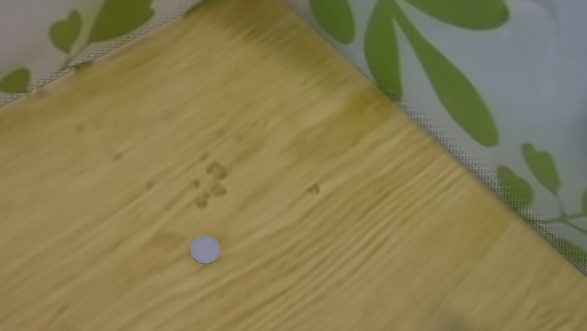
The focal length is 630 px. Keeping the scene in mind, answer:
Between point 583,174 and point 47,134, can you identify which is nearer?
point 583,174

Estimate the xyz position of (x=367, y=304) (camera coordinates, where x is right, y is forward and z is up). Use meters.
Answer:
(0.049, 0.418, -0.092)

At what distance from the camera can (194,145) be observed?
454 millimetres

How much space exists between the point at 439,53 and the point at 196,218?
0.200 meters

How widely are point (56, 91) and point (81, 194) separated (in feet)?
0.285

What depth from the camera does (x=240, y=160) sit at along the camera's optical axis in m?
0.455

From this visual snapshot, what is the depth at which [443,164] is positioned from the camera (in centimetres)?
49.0

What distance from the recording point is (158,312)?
1.271 feet

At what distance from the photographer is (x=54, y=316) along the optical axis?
37.4cm

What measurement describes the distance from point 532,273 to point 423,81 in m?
0.160

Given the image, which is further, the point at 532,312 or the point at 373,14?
the point at 373,14

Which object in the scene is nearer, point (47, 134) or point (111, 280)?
point (111, 280)

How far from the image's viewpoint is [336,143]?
0.480 meters

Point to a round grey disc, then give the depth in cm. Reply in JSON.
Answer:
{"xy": [199, 251], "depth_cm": 41.0}

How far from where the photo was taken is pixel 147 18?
18.74 inches

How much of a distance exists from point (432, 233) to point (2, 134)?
30.7 centimetres

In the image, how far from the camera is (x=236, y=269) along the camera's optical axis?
41.2 cm

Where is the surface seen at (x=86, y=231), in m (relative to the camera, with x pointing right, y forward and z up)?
(-0.133, 0.404, -0.042)
